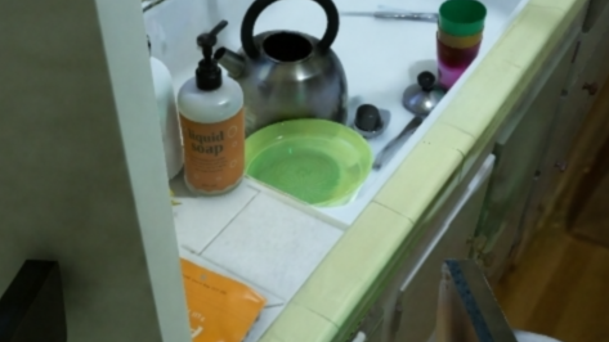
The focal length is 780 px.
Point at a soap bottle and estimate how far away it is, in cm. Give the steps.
Location: (204, 151)
Edges: (182, 137), (244, 134)
Apparent span = sqrt((244 - 182)^2 + (137 - 134)^2) = 62 px
Actual span: about 6.4 cm
Depth = focal length * actual span / apparent span = 780 * 6.4 / 62 = 80.5 cm
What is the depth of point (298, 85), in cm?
108.2
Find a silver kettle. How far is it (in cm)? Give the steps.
Location: (300, 68)
Edges: (224, 68), (334, 52)
Apparent span = sqrt((334 - 224)^2 + (68 - 52)^2) = 111 px
Actual span: about 15.9 cm
Depth = focal length * actual span / apparent span = 780 * 15.9 / 111 = 111.7 cm
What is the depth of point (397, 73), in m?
1.29
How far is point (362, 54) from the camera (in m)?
1.33
